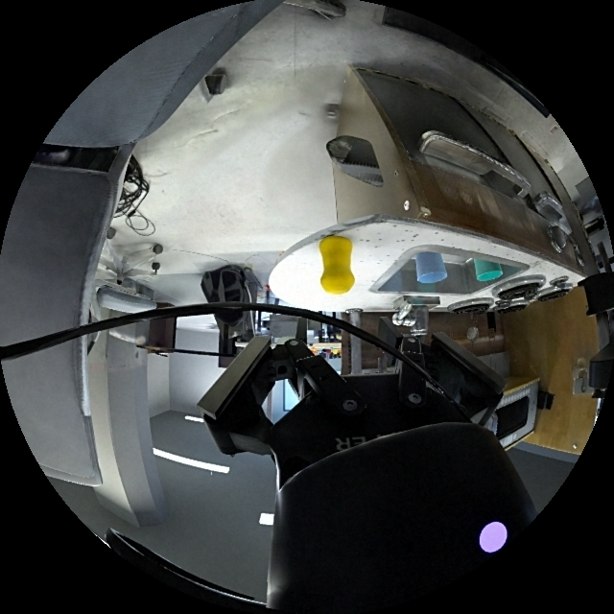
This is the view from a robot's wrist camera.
Q1. Tell me the distance between the spot at pixel <186, 215> and the yellow toy near <334, 271>.
Options: 24.2 inches | 42.8 inches | 13.6 inches | 76.0 inches
A1. 42.8 inches

Q2. which is deeper the spot at pixel <237, 363> or the spot at pixel <323, 247>
Options: the spot at pixel <323, 247> | the spot at pixel <237, 363>
A2. the spot at pixel <323, 247>

Q3. Can you tell me which is farther away, the yellow toy near <334, 271> or the spot at pixel <332, 389>?
Options: the yellow toy near <334, 271> | the spot at pixel <332, 389>
A3. the yellow toy near <334, 271>

Q4. From this vantage point, how far off is the spot at pixel <186, 215>?
Options: 17.6 inches | 36.5 inches
A4. 36.5 inches

